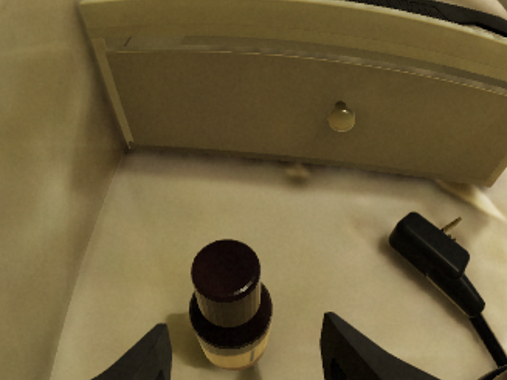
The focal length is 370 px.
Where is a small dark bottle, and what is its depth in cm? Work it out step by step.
Location: (231, 342)
Endpoints: (195, 332), (271, 324)
Size in pixels = √((271 - 195)² + (332 - 324)²) = 76 px
True size ≈ 2.8 cm
Depth = focal length × true size / size in pixels = 370 × 2.8 / 76 = 13.6 cm
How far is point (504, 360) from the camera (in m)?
0.151
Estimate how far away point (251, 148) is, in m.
0.219
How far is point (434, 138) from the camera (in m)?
0.189
